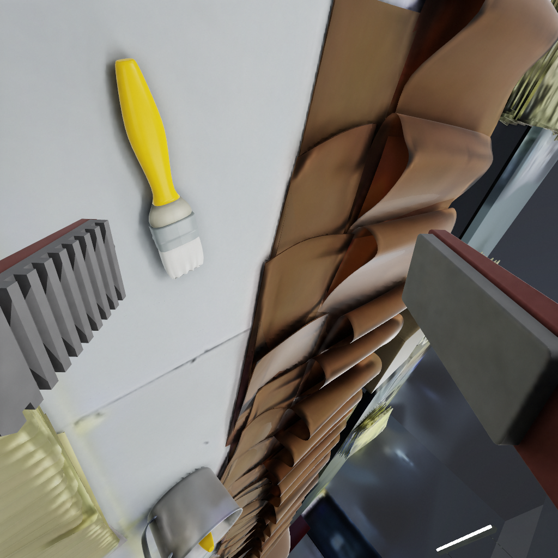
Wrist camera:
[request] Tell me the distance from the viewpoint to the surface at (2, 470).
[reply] 0.233 meters.
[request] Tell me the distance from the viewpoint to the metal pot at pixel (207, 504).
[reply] 0.505 meters.
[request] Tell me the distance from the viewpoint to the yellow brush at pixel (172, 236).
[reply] 0.216 meters.
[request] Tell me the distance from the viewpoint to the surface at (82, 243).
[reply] 0.062 meters.
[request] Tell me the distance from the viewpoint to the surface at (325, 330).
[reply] 0.563 meters.
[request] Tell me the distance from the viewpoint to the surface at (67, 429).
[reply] 0.275 meters.
